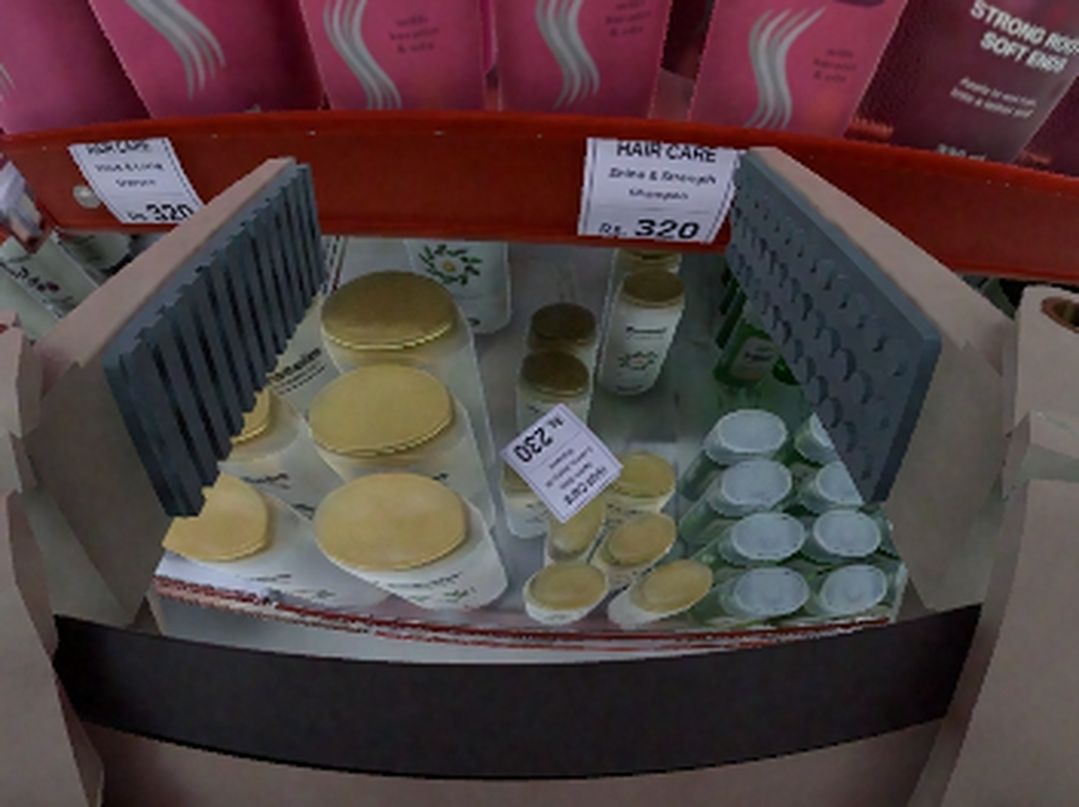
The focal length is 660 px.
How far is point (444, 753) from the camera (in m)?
0.020
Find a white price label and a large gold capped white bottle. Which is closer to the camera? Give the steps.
White price label: at (573, 466), depth ≈ 31.3 cm
Large gold capped white bottle: at (386, 417), depth ≈ 24.2 cm
Compare the depths: 24.2 < 31.3
Closer to the camera: large gold capped white bottle
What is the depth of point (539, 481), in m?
0.309
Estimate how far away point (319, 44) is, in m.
0.140
